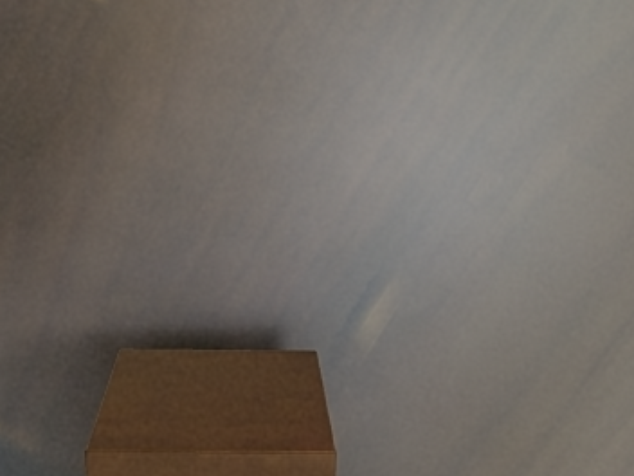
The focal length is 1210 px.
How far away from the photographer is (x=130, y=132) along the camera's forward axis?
243mm

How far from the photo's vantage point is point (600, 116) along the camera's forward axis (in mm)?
252

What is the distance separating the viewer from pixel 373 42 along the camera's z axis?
244 mm

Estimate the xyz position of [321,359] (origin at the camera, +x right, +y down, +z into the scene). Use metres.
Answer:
(0.001, 0.026, 0.257)

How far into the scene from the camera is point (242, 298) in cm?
25.2

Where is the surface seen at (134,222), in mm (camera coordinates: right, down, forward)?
(-38, -3, 247)

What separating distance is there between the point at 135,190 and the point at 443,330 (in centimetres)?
7.1

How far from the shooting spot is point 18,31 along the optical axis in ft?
0.776

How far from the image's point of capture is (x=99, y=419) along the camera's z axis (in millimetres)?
198

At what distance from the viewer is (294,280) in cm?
25.3

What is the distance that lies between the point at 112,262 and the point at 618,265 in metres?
0.106

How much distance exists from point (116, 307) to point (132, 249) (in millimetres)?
13

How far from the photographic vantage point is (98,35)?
23.8 cm

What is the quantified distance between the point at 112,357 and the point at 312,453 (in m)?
0.077

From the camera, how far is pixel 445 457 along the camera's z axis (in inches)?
10.40

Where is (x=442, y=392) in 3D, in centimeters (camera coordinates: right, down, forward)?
(2.7, 3.3, 26.1)
